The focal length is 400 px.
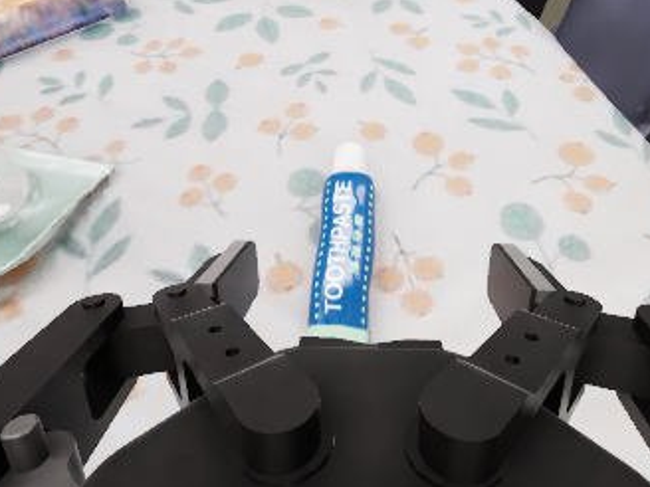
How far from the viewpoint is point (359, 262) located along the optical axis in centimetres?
24.6

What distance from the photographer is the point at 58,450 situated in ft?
0.240

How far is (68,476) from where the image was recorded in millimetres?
70

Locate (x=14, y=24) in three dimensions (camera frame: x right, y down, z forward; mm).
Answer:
(-296, -214, 395)

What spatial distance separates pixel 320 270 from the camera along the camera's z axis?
246 mm

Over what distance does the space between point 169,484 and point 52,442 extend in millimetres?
30

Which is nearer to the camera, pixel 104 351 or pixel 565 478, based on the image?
pixel 565 478

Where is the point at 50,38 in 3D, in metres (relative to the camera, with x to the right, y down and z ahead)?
(-0.278, -0.213, 0.418)

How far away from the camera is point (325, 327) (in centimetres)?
23.5

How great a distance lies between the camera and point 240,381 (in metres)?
0.064

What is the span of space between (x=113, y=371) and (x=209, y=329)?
0.040 meters

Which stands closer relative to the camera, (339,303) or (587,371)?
(587,371)

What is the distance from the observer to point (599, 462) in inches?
2.21

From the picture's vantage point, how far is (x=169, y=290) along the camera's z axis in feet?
0.348

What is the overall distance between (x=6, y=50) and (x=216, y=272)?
17.54 inches

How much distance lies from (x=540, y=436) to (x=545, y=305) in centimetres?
4.1

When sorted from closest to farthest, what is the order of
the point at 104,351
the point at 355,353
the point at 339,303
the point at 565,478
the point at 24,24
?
1. the point at 565,478
2. the point at 355,353
3. the point at 104,351
4. the point at 339,303
5. the point at 24,24

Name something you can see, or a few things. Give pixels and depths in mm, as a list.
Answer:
- blue toothpaste tube (337, 293): 237 mm
